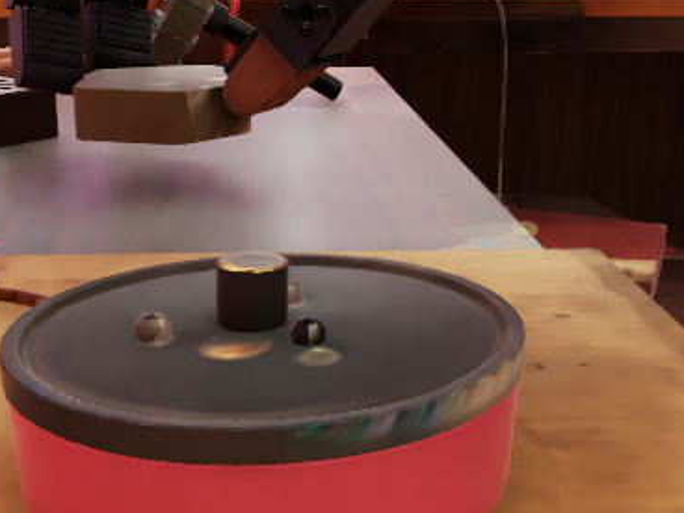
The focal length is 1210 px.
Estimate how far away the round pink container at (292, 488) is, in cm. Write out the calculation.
Real span ≈ 7.5 cm
Edge pixels: (24, 499), (505, 481)
Span in the image = √((505 - 24)² + (499 - 481)²) = 481 px
Distance = focal length · real span / span in the image = 1210 · 7.5 / 481 = 18.9 cm
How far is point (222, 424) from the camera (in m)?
0.164
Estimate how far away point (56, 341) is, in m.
0.201
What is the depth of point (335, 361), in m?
0.186
